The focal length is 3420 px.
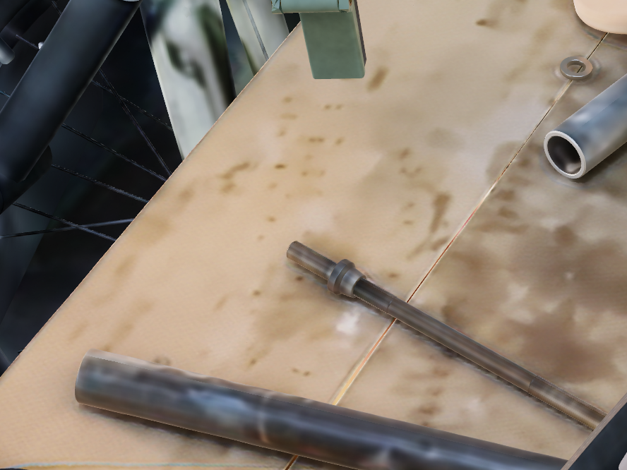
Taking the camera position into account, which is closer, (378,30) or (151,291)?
(151,291)

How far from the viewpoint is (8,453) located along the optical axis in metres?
1.529

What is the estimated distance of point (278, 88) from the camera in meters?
1.716

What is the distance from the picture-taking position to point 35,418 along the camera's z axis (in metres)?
1.545

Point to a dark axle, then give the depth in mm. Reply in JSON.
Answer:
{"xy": [389, 303], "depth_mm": 1589}

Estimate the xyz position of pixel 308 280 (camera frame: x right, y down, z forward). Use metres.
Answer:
(-0.002, 0.022, 1.616)

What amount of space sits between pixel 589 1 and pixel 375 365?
0.888ft

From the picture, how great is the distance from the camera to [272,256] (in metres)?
1.627

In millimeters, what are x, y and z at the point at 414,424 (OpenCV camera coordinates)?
(45, 84, 1515)

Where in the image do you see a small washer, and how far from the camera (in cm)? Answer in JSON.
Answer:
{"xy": [575, 75], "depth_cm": 172.4}

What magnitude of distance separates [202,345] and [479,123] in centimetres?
20.8

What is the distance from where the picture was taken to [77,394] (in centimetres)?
153.8

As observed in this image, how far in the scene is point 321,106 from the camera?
1.707 metres

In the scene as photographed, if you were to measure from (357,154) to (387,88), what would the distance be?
0.053 m

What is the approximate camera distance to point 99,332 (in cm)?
158.7

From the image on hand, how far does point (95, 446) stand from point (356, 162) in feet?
0.745

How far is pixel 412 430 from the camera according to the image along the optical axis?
1.509 m

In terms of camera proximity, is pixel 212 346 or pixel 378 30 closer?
pixel 212 346

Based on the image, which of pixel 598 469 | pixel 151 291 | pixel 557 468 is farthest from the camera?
pixel 151 291
